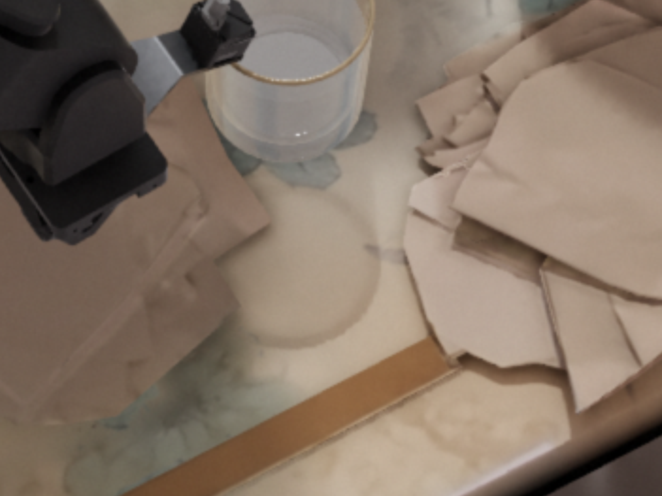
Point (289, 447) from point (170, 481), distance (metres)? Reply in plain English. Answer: Measured point to point, point (289, 447) and point (170, 481) are 0.06 meters apart.
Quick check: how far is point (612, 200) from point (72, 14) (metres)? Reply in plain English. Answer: The distance separating point (612, 200) and point (72, 14) is roughly 0.38 meters.
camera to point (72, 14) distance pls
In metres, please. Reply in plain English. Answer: Point (72, 14) sits 2.57 meters from the camera.
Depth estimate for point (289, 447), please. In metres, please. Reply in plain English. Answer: Point (289, 447) has a depth from the camera of 2.79 meters.
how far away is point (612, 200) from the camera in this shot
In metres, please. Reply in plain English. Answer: The scene depth at point (612, 200) is 2.84 meters.
